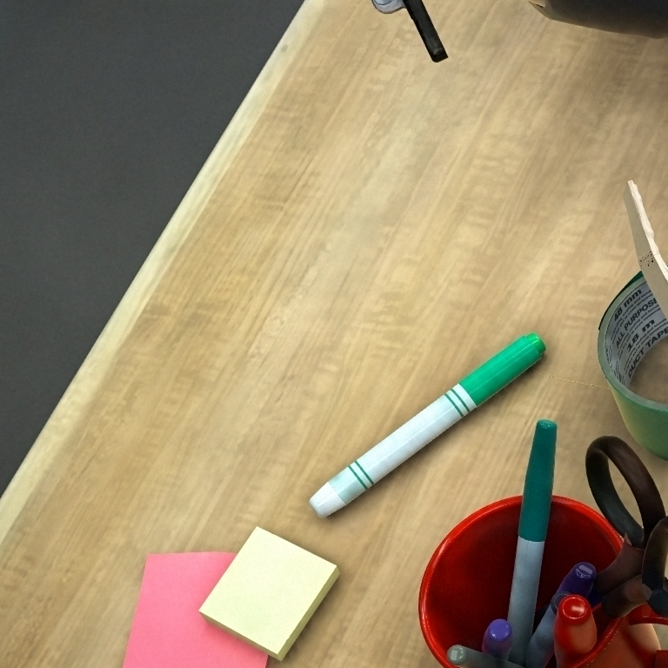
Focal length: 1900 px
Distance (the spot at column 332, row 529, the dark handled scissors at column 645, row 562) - 10 in
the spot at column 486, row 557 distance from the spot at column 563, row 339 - 6 in
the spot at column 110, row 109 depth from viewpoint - 106 in
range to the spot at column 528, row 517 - 31 in
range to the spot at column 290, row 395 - 39 in
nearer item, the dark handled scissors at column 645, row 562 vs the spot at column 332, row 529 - the dark handled scissors at column 645, row 562
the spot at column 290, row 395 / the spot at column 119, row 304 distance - 5 in
